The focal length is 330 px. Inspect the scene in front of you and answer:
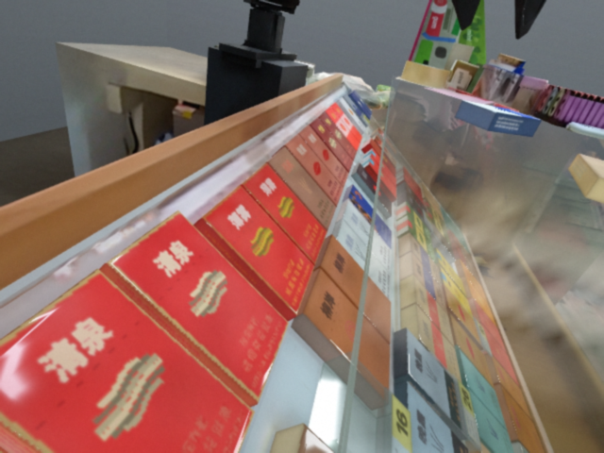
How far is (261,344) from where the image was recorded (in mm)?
176

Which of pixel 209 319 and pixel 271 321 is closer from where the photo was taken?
pixel 209 319

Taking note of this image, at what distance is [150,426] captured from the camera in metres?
0.117

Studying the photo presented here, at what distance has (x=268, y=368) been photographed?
6.73 inches

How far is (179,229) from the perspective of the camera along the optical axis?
0.578ft

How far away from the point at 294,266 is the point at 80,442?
5.79 inches

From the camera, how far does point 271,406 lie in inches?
7.05

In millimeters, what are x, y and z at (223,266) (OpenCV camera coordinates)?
(-44, 22, 185)

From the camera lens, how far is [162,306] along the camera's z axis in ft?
0.477

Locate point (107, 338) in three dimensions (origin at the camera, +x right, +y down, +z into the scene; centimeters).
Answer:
(-7.1, 4.1, 12.2)

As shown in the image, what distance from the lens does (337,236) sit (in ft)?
1.081

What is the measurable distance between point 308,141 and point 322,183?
68mm

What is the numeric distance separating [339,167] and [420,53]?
684 mm

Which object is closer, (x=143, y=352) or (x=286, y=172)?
(x=143, y=352)

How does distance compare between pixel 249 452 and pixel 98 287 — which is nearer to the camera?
pixel 98 287

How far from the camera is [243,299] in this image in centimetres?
18.3

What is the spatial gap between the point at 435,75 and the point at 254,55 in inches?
18.66

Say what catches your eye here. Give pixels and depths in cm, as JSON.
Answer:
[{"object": "taupe cigarette pack", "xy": [286, 161], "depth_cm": 31.1}, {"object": "red cigarette pack", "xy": [339, 113], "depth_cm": 59.0}]
